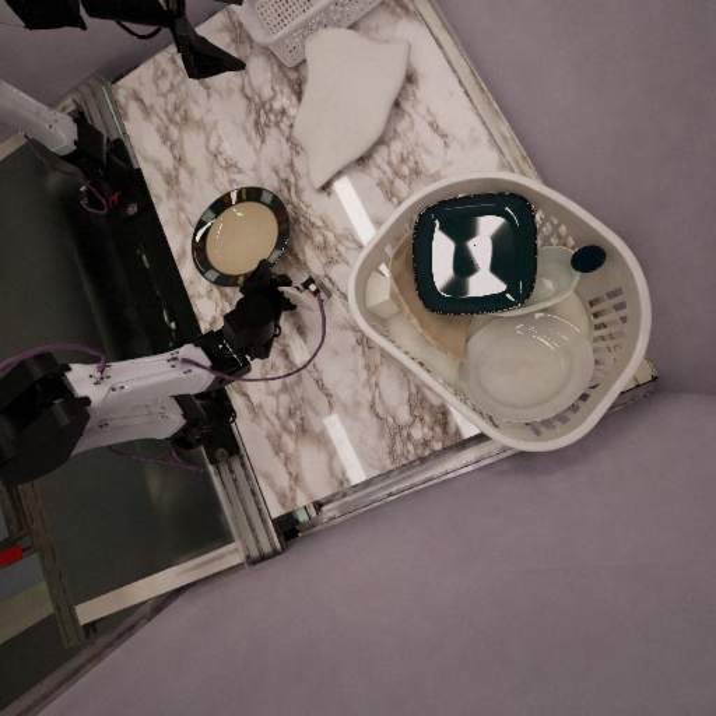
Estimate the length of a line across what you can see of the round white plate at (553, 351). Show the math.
Physical span ~ 20.8 cm
Edges: (481, 410), (570, 322)
Span in pixels = sqrt((570 - 481)**2 + (410 - 322)**2) = 125 px
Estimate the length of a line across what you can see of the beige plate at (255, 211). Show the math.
Physical span ~ 21.9 cm
Edges: (193, 260), (286, 210)
Span in pixels = sqrt((286 - 193)**2 + (260 - 210)**2) = 106 px
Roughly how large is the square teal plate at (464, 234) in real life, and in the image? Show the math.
Physical span ~ 19.0 cm
Edges: (412, 253), (536, 253)
Span in pixels = 536 - 412 = 124 px
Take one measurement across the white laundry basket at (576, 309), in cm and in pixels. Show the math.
Physical span ~ 41.2 cm
Edges: (397, 207), (620, 392)
Span in pixels = sqrt((620 - 397)**2 + (392 - 207)**2) = 290 px
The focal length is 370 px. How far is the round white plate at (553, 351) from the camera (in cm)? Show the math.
Distance = focal length * physical span / span in pixels = 370 * 20.8 / 125 = 61.6 cm
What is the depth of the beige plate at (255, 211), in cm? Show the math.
Distance = focal length * physical span / span in pixels = 370 * 21.9 / 106 = 76.4 cm
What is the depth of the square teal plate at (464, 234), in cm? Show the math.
Distance = focal length * physical span / span in pixels = 370 * 19.0 / 124 = 56.7 cm
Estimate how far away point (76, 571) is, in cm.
82.7
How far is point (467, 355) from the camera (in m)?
0.637
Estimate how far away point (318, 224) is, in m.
0.771
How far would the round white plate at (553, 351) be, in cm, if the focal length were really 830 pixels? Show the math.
Distance = focal length * physical span / span in pixels = 830 * 20.8 / 125 = 138.1 cm
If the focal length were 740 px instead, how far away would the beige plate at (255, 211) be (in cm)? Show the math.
Distance = focal length * physical span / span in pixels = 740 * 21.9 / 106 = 152.9 cm
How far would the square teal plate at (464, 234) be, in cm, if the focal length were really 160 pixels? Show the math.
Distance = focal length * physical span / span in pixels = 160 * 19.0 / 124 = 24.5 cm
